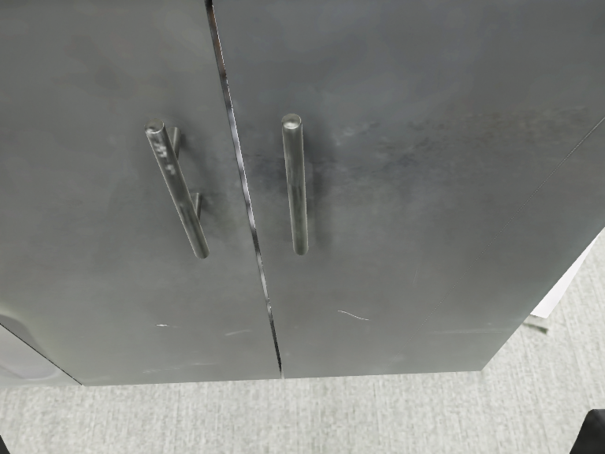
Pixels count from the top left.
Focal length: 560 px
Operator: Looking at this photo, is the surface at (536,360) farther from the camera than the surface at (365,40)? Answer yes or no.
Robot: yes
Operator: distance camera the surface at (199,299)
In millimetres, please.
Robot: approx. 604 mm
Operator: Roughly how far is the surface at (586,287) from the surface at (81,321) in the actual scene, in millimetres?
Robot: approx. 886 mm
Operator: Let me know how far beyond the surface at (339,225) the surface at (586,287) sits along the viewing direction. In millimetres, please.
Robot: approx. 574 mm
